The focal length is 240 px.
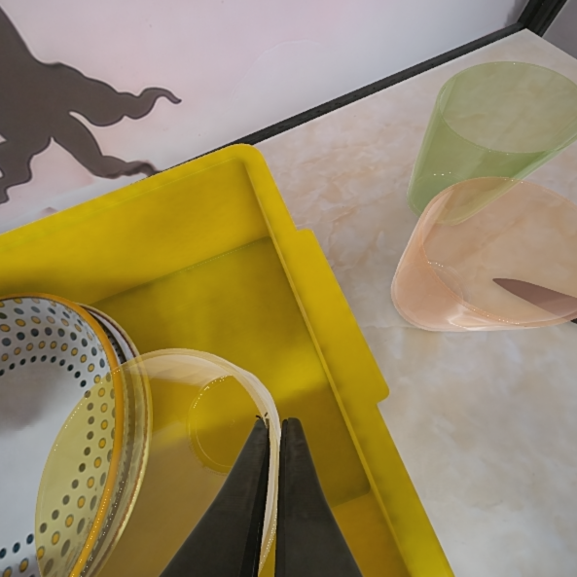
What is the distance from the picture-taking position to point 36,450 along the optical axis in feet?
0.53

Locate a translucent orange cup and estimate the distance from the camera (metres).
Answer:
(542,242), 0.142 metres

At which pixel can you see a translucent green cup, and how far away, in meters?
[505, 130], 0.188 meters

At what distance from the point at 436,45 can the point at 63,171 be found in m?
0.52

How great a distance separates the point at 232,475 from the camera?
2.45 inches

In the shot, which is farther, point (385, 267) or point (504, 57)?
point (504, 57)

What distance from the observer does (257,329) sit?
20.7 cm

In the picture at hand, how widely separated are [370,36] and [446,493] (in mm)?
466

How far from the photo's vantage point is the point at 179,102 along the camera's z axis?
0.865ft

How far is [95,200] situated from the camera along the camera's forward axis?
147 millimetres

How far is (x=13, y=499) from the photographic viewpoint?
15.4cm

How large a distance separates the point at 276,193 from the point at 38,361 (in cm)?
22.1

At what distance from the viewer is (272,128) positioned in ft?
1.02

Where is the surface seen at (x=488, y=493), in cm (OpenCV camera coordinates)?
(13.2, 13.4, 16.2)

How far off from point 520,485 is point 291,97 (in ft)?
1.42

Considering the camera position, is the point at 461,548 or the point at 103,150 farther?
the point at 103,150

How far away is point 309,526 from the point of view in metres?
0.05

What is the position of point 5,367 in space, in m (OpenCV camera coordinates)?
(-0.220, 0.061, 0.183)

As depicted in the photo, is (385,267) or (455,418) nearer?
(455,418)
